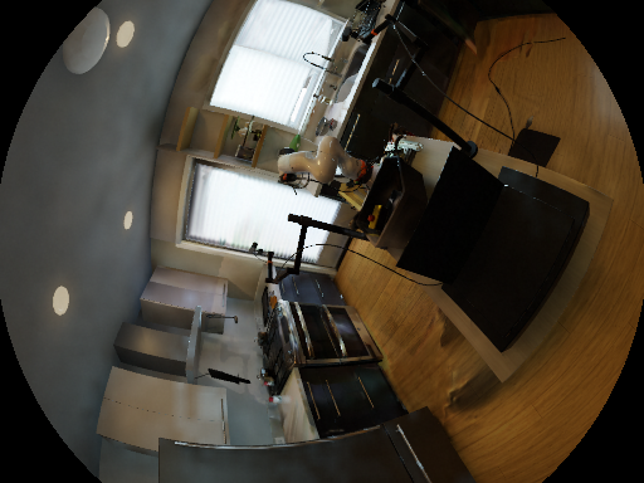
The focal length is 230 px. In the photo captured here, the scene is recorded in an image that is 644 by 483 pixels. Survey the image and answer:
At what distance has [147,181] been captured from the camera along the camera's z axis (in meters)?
1.68

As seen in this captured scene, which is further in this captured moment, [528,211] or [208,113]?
[208,113]

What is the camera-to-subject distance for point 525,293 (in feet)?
1.23

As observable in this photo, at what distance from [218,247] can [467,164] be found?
2.59 meters

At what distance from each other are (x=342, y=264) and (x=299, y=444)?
232.0cm

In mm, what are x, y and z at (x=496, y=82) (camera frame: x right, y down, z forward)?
(1444, -1319, 1127)

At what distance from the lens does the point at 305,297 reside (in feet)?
7.86

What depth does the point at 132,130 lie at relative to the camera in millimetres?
1087

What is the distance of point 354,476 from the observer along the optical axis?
0.69m

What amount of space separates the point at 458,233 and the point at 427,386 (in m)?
1.50

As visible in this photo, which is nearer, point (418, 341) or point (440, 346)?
point (440, 346)

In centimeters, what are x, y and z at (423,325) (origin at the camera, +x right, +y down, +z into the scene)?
(81.2, 67.1, 159.7)

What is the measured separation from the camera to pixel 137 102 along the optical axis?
3.255 feet

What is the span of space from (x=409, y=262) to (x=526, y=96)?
1.72m

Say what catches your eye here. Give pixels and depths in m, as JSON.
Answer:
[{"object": "oven door", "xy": [322, 354], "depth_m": 1.648}]

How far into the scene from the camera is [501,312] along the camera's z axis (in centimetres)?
42.3

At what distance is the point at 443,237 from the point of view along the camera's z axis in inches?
20.85

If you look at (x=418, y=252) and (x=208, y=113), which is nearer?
(x=418, y=252)
